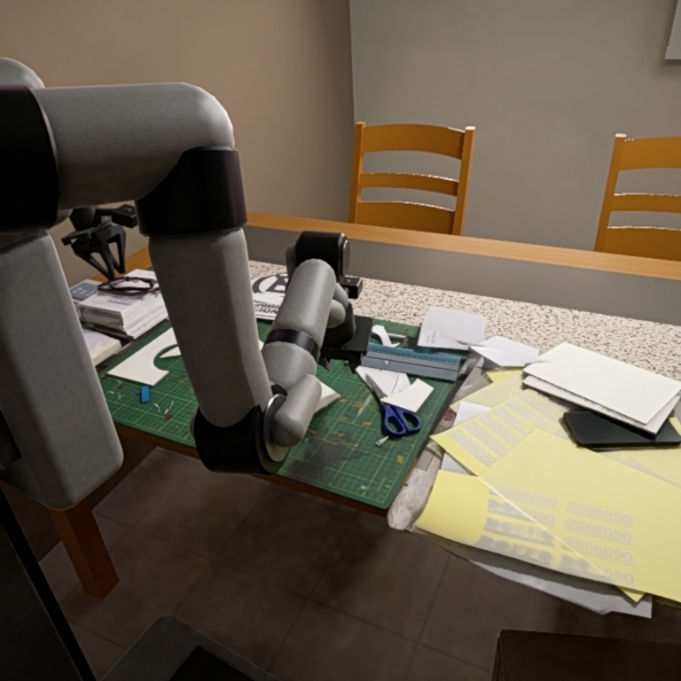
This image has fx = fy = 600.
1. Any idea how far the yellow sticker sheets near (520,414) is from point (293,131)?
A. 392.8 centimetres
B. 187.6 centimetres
B
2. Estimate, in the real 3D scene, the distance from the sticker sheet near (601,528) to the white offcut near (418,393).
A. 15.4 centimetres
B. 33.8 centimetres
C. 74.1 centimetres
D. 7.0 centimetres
B
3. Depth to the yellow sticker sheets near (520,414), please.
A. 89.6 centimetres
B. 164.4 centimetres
A
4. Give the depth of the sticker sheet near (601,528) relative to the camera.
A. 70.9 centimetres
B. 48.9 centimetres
A
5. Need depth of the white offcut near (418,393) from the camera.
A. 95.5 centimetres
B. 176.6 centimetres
A
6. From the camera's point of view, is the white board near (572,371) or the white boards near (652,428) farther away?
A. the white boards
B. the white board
B
